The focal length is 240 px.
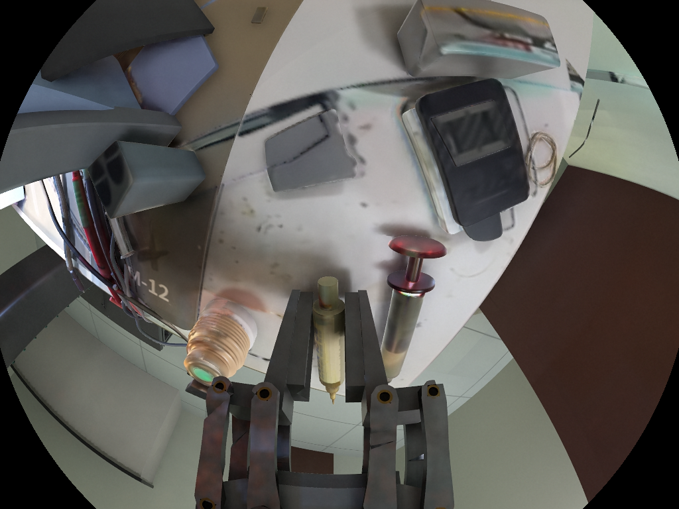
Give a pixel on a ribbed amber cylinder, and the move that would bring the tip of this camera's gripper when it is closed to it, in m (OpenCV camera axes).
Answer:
(211, 347), offset (-0.071, 0.025, -0.014)

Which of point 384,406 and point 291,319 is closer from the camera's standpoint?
point 384,406

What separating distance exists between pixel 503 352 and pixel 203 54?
1.870 metres

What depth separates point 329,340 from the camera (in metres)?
0.130

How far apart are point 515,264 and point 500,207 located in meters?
1.067

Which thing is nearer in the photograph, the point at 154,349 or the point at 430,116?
the point at 430,116

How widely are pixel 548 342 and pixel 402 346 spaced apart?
84.0 centimetres

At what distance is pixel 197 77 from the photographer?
8.9cm

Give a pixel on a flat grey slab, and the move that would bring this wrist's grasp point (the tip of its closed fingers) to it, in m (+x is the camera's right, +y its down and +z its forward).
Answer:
(304, 156), offset (-0.012, -0.080, -0.022)

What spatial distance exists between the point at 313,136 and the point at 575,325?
0.940 m

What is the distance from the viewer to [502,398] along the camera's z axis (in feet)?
4.074

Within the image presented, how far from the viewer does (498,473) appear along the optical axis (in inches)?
34.84

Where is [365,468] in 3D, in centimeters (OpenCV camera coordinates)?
(1.1, 9.1, 7.4)

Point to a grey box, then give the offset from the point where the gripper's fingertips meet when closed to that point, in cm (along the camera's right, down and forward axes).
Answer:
(439, 47), offset (4.2, -10.7, -7.6)

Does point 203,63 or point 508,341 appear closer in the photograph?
point 203,63

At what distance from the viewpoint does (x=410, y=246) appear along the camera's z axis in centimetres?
12.2

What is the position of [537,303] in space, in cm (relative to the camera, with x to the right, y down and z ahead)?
(76.2, 19.0, 70.2)

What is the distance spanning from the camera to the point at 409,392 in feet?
0.272

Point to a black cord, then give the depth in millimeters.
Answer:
[100,276], 132 millimeters

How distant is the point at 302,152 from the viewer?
0.114 m

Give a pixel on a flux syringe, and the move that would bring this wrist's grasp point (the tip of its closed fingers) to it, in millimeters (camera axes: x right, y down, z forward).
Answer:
[401, 322], offset (43, 11, 2)

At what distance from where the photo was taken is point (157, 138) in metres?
0.092
